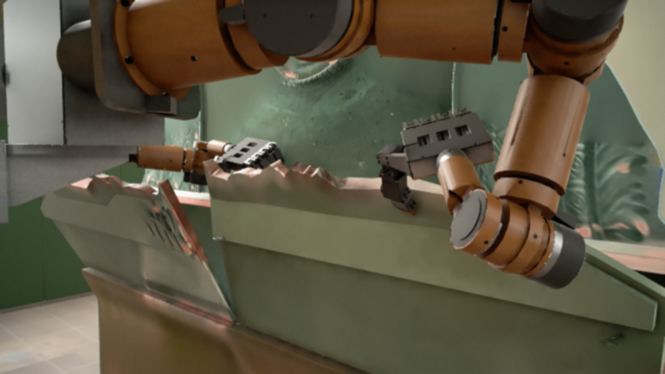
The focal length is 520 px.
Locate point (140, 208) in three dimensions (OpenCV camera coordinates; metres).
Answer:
(-0.500, 0.055, 1.343)

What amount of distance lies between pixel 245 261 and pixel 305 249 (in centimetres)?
25.1

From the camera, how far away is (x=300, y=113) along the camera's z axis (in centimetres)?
153.1

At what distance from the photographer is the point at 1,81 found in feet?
3.563

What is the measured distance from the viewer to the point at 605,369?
748 millimetres

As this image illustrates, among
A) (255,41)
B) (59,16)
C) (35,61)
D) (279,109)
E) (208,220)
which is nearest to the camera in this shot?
(255,41)

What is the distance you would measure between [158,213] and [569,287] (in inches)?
37.66

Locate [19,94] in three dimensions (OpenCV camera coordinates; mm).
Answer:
(-562, -166, 925)

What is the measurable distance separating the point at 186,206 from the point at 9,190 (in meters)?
1.163

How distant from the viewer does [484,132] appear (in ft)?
2.528

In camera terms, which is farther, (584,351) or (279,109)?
(279,109)

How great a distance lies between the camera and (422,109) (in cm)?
124.9

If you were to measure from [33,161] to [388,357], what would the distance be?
73.9 centimetres

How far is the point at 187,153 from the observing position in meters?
1.664

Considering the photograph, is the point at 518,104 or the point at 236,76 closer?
the point at 518,104

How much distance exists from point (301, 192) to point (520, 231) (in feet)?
1.846

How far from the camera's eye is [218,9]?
2.127ft

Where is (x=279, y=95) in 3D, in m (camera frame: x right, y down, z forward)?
(-0.164, -0.282, 1.587)

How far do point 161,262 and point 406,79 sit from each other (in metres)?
0.855

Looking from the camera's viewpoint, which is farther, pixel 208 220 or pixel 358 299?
pixel 208 220

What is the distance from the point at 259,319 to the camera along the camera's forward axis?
1.313m

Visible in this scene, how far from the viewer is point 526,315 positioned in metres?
0.806

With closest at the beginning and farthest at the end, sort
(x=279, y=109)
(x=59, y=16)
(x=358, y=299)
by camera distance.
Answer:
(x=59, y=16)
(x=358, y=299)
(x=279, y=109)
